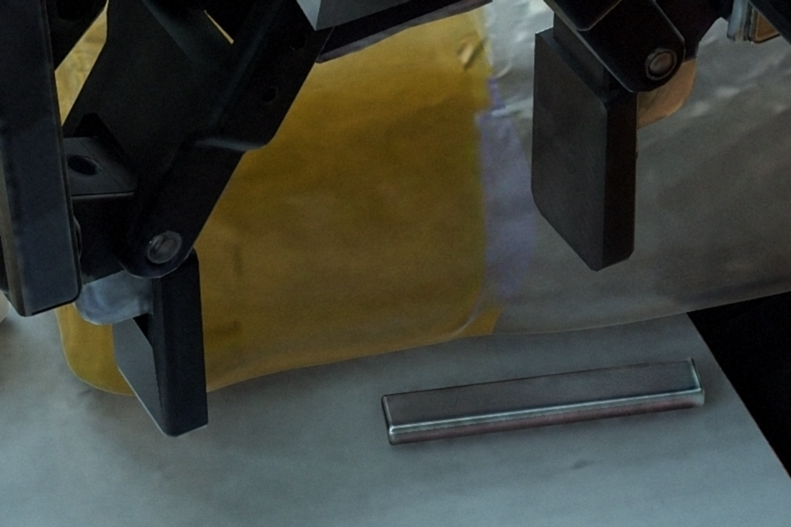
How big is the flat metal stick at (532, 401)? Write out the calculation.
Physical size ~ 5.9 cm
Edges: (384, 420), (700, 381)
Size in the image = sqrt((700 - 384)**2 + (420 - 381)**2) = 318 px
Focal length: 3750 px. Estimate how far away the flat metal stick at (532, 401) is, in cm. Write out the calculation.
Distance = focal length * physical size / size in the image = 3750 * 5.9 / 318 = 69.6 cm
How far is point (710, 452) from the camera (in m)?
0.679
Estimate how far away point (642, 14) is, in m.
0.569
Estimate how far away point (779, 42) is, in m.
0.678
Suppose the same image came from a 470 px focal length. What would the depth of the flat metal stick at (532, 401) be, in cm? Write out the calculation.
Distance = focal length * physical size / size in the image = 470 * 5.9 / 318 = 8.7 cm
